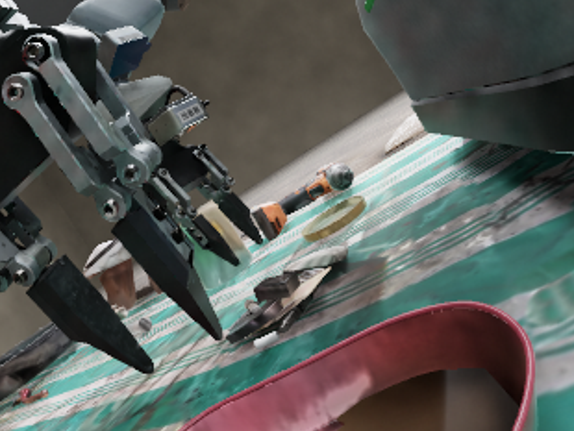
For this image, determine the depth of the orange impact wrench @ 343,180. I need it in mm. Digits only.
=> 763
How far does the wheel @ 26,357 lie from the point of view of this shot? I need it in mm. Digits only.
=> 773
Need depth of the yellowish plastic lid @ 313,228 from the camera. I need it in mm. Digits only.
=> 667
How far does the camera sit from the spot at 500,43? I need it in mm. Digits only.
=> 206
How much farther from the viewer is the spot at 156,4 than the spot at 99,13? I need it in mm. Digits only.
=> 87
When you look at this photo, can you tell me which of the two, the spot at 487,32 or the spot at 497,370, is positioned farther away from the camera that took it?
=> spot at 487,32
Kindly provide the distance between the yellowish plastic lid @ 313,228 and the wheel @ 26,357. I need it in mm. Digits only.
=> 715
